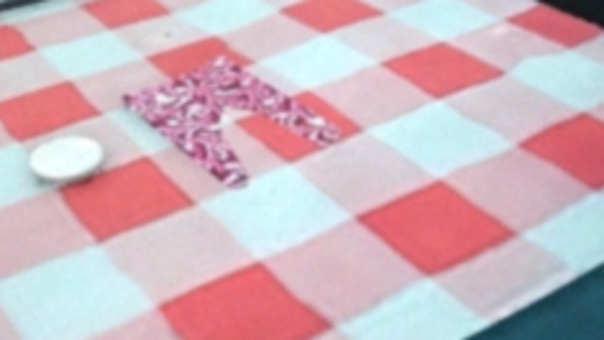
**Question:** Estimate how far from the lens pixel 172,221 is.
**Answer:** About 313 millimetres.

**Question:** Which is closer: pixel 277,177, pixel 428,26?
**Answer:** Pixel 277,177.

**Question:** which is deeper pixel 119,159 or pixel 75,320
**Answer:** Pixel 119,159.

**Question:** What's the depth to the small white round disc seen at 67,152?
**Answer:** About 337 millimetres.

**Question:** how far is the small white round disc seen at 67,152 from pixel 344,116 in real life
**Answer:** About 116 millimetres.

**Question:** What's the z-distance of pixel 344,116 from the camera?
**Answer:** About 370 millimetres.

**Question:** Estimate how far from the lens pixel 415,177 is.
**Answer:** About 335 millimetres.

